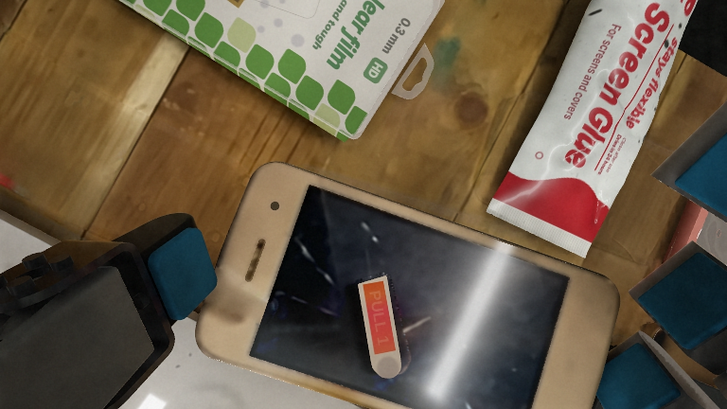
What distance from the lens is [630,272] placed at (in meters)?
0.21

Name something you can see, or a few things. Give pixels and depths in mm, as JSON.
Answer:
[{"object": "white glue tube", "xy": [558, 160], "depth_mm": 188}]

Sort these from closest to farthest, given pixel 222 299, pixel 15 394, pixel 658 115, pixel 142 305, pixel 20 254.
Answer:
pixel 15 394 → pixel 142 305 → pixel 222 299 → pixel 20 254 → pixel 658 115

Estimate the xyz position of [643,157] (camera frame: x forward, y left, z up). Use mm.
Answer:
(206, -158, 26)

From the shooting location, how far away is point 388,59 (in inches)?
6.88

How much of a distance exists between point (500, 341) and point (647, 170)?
0.16 metres

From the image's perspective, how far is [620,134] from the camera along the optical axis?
0.614ft

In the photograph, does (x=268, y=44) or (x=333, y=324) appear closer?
(x=333, y=324)

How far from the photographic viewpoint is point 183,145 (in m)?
0.18

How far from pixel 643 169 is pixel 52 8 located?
316 millimetres

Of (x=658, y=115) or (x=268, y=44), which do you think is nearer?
(x=268, y=44)

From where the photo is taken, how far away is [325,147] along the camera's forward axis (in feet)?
0.61

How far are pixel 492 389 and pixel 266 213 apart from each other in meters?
0.09

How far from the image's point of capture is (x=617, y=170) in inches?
7.53

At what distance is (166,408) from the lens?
170mm

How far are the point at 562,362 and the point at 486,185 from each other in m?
0.10

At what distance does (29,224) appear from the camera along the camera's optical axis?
173mm

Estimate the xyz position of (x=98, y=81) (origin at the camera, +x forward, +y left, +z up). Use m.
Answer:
(0.175, 0.127, 0.059)
